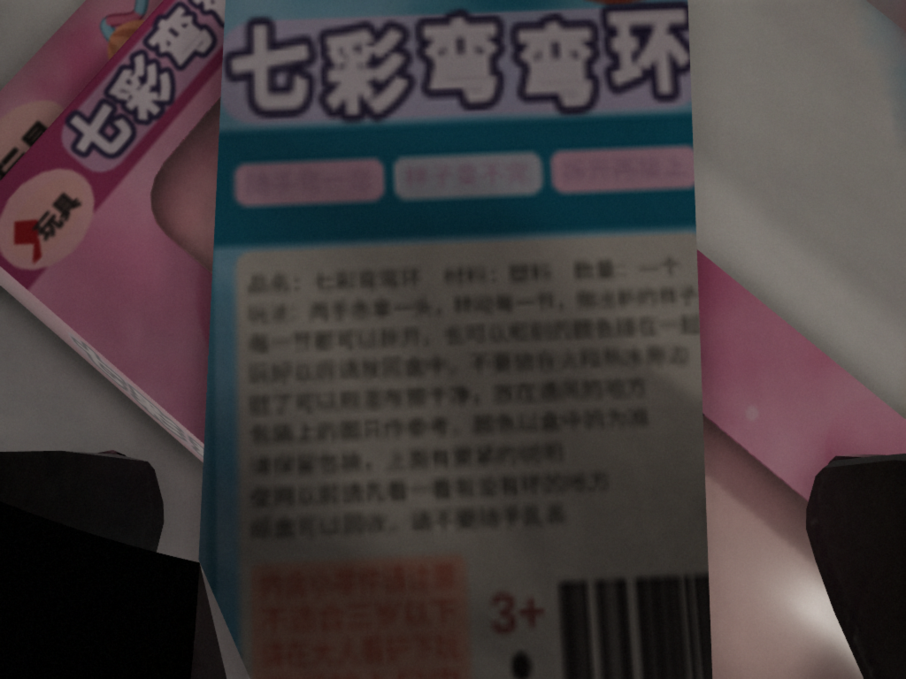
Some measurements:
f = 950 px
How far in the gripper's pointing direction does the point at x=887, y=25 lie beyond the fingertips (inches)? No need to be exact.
4 inches ahead.

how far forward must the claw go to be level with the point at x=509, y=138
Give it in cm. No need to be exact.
Roughly 3 centimeters ahead of the tips.

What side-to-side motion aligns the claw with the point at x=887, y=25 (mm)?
Maybe 83 millimeters right.

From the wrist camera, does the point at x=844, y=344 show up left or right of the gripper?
My answer: right.

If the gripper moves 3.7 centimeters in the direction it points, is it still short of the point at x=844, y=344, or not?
Yes.

